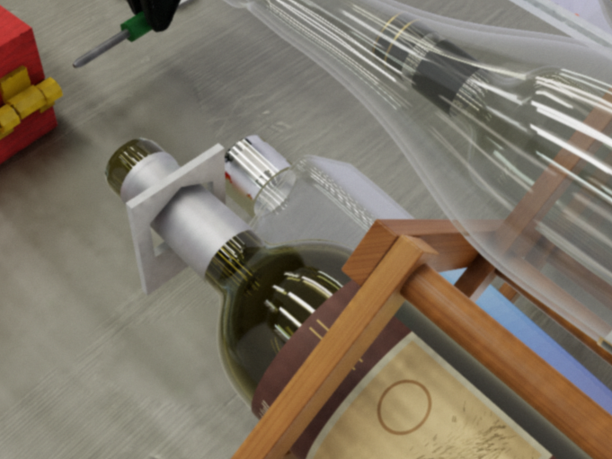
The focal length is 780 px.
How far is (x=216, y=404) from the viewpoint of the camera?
43.9cm

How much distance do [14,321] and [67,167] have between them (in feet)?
0.392

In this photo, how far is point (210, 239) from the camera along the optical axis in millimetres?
309

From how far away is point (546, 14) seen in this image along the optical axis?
2.262ft

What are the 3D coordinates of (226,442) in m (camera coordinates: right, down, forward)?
(-0.043, 0.117, 0.426)

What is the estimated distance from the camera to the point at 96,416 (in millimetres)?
429

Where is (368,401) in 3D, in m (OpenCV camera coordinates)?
(0.020, 0.056, 0.254)

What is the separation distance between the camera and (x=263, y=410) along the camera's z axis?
0.912ft

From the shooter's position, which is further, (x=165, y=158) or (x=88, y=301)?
(x=88, y=301)

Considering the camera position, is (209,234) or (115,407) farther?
(115,407)

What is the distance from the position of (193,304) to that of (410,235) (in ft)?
0.881

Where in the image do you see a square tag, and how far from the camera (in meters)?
(211, 168), 0.326 meters

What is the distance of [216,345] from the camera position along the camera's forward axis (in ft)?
1.510

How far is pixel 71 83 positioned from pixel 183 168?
0.981ft

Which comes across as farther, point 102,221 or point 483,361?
point 102,221

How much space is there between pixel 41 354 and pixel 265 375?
226 millimetres

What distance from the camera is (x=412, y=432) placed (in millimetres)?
248

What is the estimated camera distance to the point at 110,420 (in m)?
0.428
